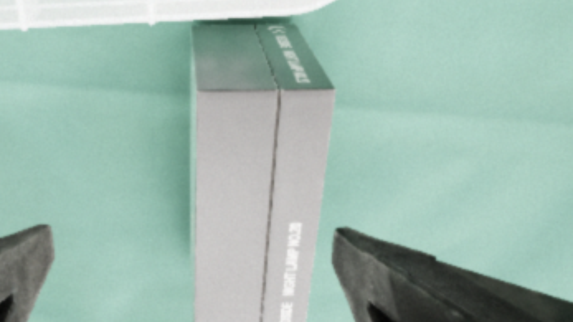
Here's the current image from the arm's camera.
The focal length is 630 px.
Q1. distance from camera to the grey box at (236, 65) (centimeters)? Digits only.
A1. 25.9

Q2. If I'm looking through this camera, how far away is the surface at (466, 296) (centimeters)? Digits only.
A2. 11.3

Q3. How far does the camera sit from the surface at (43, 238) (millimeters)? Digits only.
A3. 150

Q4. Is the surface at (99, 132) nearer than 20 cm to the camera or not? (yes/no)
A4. no

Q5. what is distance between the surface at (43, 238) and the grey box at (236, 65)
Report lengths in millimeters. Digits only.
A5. 130

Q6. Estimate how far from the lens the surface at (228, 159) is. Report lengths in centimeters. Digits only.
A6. 24.7

